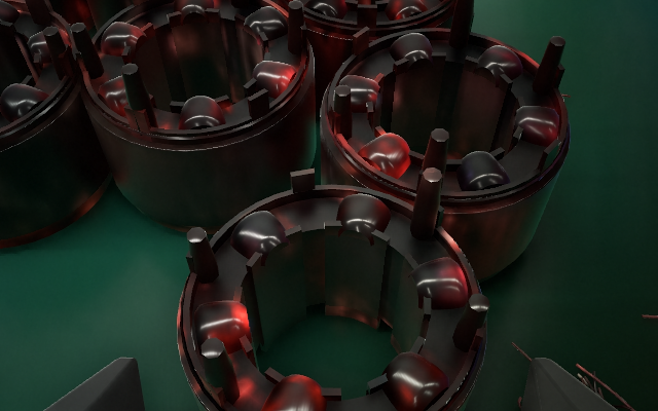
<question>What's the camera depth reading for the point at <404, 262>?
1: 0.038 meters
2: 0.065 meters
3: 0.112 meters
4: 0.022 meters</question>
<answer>3</answer>
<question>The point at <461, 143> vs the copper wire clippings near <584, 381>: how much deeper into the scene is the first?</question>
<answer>0.029 meters</answer>
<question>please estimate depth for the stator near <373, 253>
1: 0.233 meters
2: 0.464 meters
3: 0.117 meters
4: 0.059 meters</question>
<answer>3</answer>
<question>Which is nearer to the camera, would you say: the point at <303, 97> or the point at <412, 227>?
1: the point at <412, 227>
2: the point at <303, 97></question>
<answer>1</answer>
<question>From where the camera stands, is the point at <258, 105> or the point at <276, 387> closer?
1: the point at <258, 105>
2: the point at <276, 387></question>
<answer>2</answer>
